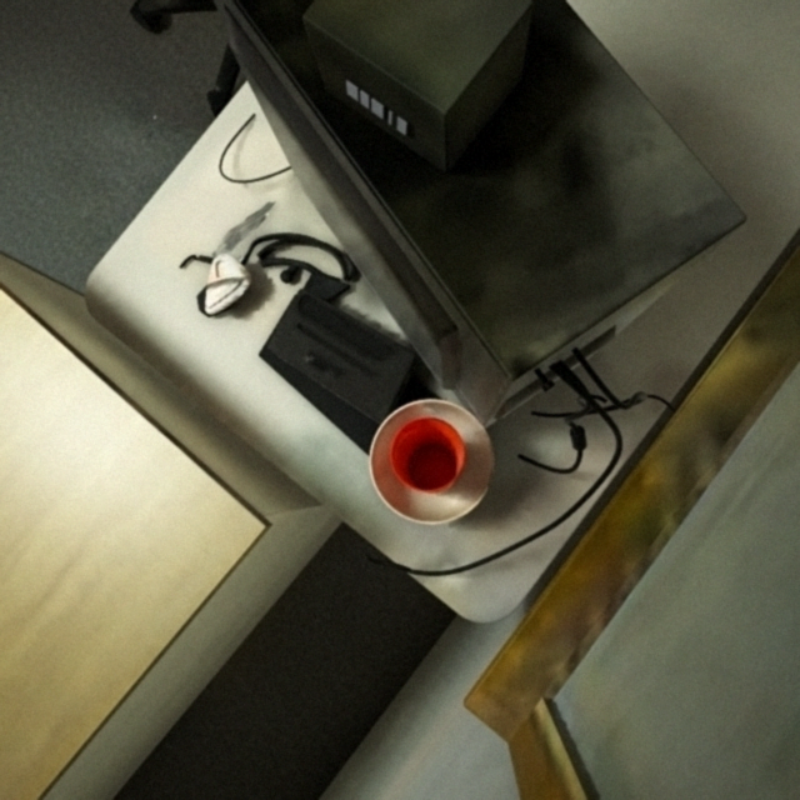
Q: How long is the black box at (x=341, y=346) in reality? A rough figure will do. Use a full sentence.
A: Tip to tip, the black box at (x=341, y=346) measures about 0.19 m.
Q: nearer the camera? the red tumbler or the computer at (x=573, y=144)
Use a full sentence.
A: In the comparison between the red tumbler and the computer at (x=573, y=144), the closer to the camera is the computer.
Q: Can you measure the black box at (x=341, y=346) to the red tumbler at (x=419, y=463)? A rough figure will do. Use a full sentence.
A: Measured point to point, the black box at (x=341, y=346) and the red tumbler at (x=419, y=463) are 0.18 m apart.
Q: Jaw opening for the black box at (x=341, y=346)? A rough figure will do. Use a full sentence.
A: The black box at (x=341, y=346) is roughly 0.10 m across.
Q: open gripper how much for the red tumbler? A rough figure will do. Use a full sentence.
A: From the image, the width of the red tumbler is estimated at 0.08 m.
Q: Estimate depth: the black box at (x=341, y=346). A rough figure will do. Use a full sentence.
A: Judging by eye, the black box at (x=341, y=346) is 0.80 m from the camera.
